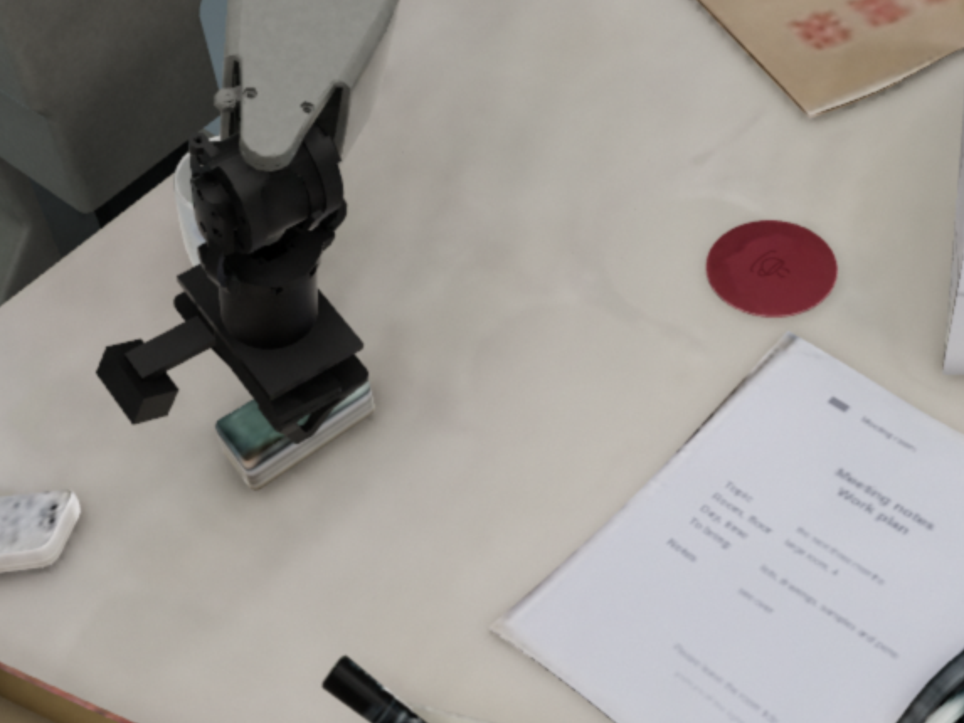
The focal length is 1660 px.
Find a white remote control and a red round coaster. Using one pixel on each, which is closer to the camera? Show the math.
White remote control: pixel (41, 540), depth: about 103.7 cm
Red round coaster: pixel (737, 263), depth: about 116.4 cm
Compare the depths: 103.7 < 116.4
Answer: white remote control
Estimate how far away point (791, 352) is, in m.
1.105
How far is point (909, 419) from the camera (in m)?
1.064
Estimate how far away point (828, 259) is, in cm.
115.8
